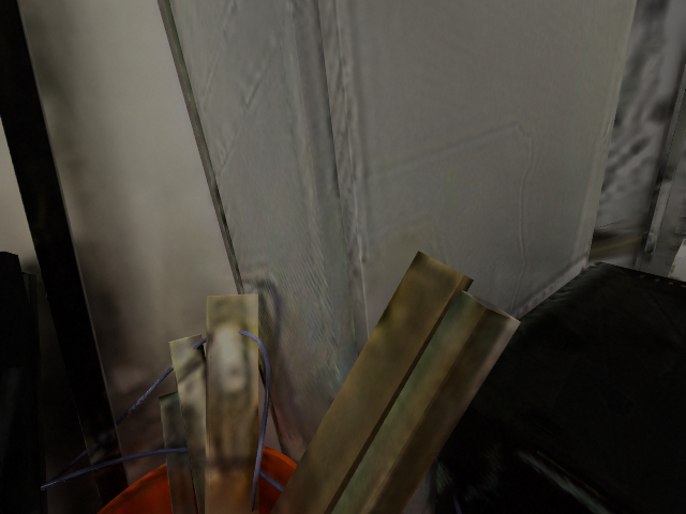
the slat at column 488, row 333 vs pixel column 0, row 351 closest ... The slat at column 488, row 333.
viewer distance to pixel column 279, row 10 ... 22.0 centimetres.
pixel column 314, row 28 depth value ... 22.3 centimetres.
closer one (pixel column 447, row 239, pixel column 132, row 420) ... Pixel column 447, row 239.
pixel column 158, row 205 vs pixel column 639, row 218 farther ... Pixel column 639, row 218.
